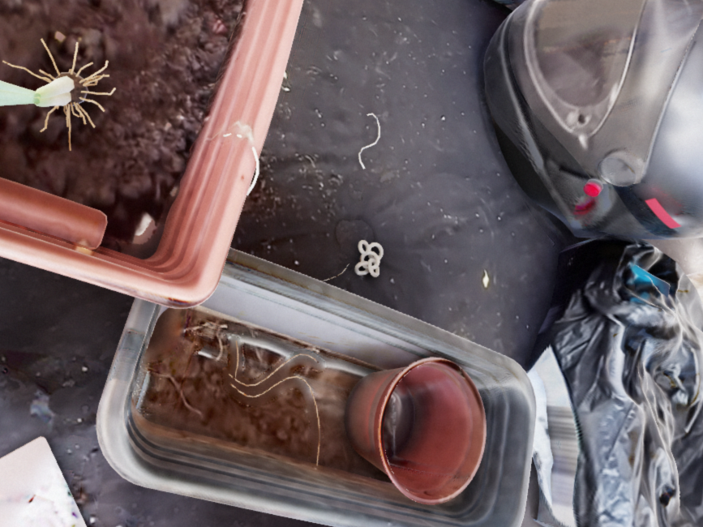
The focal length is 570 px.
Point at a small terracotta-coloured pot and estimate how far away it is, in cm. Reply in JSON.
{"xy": [439, 447], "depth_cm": 46.9}
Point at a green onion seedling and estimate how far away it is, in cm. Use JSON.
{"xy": [73, 91], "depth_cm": 32.0}
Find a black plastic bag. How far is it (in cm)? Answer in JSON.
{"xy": [655, 486], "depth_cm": 51.4}
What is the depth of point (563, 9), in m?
0.544
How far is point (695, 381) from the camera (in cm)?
59.5
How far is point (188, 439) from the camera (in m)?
0.389
